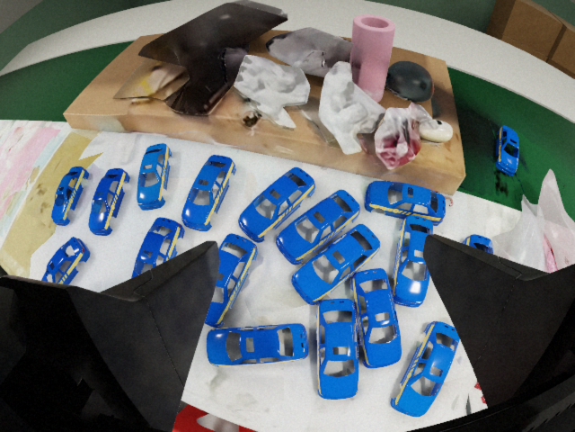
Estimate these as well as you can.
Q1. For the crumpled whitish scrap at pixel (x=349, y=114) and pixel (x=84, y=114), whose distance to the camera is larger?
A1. pixel (x=84, y=114)

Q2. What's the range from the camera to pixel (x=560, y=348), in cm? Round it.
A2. 4cm

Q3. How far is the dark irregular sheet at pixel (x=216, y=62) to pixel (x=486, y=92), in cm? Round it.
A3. 70cm

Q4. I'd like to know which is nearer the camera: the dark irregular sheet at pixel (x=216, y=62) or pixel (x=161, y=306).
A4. pixel (x=161, y=306)

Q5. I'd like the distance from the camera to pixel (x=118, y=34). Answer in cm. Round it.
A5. 89cm

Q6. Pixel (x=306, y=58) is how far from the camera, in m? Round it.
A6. 0.43m

